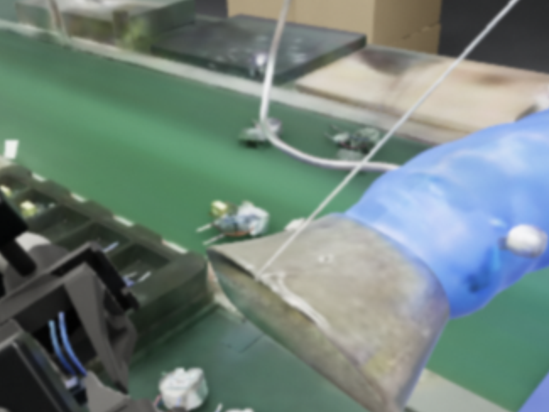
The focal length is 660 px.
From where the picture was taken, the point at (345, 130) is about 107.8 centimetres away.
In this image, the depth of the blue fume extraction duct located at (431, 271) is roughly 35.5 centimetres.
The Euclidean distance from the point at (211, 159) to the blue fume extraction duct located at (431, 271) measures 68.0 centimetres.
